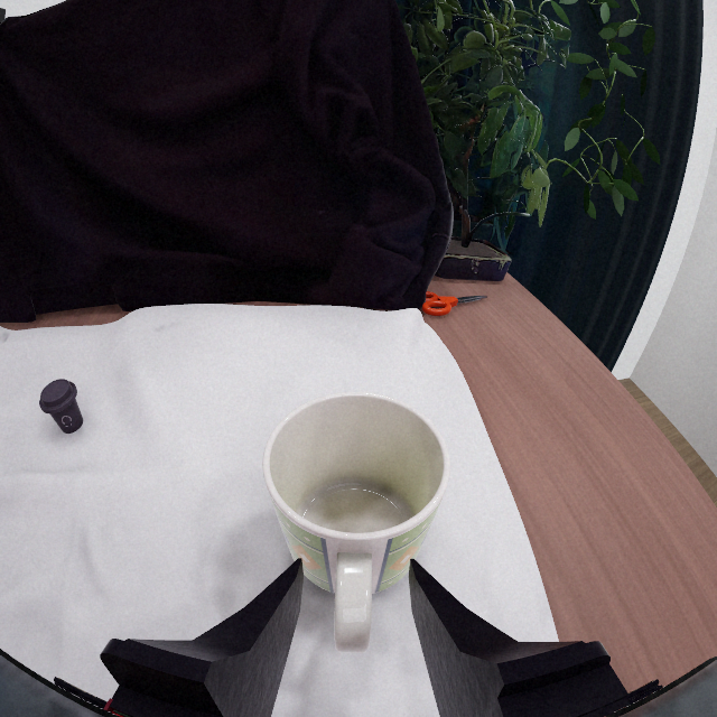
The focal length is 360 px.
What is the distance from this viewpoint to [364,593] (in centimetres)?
11.1

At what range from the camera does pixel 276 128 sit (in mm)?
344

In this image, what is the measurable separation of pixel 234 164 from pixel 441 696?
1.519ft

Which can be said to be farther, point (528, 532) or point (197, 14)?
point (197, 14)

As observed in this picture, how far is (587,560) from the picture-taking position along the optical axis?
0.608 ft

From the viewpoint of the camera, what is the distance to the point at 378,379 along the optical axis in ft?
1.067

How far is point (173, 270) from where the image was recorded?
1.298 ft

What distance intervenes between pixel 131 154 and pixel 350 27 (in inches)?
11.23

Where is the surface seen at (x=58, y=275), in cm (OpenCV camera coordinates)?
(-39.6, -11.0, 35.3)

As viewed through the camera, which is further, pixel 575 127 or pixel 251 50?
pixel 575 127

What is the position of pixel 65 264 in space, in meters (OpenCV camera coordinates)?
(-0.381, -0.122, 0.351)

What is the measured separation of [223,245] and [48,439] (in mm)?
290

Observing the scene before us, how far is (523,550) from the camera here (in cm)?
19.2

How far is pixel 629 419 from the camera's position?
11.98 inches

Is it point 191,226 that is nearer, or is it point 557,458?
point 557,458

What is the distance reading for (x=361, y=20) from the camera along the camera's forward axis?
279 mm

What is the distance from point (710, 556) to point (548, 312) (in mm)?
403
